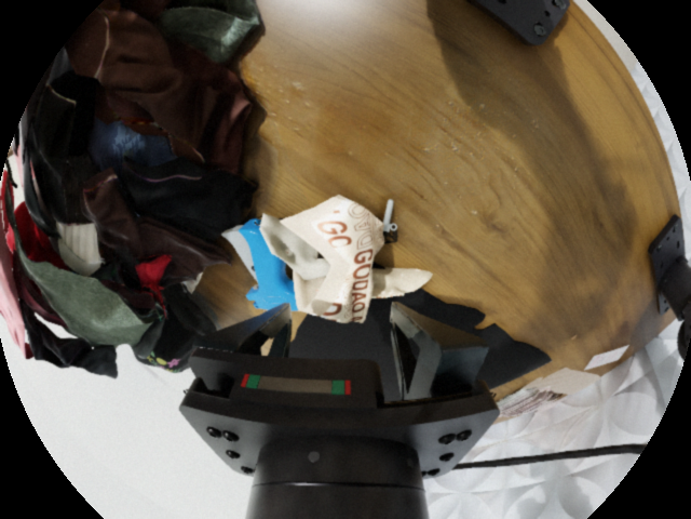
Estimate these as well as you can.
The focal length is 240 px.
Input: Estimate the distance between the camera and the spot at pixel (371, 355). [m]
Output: 0.340 m
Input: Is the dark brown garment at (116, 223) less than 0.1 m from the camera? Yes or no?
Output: no
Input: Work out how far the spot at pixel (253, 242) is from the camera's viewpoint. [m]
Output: 0.235 m
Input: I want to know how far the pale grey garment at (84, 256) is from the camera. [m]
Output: 0.136 m
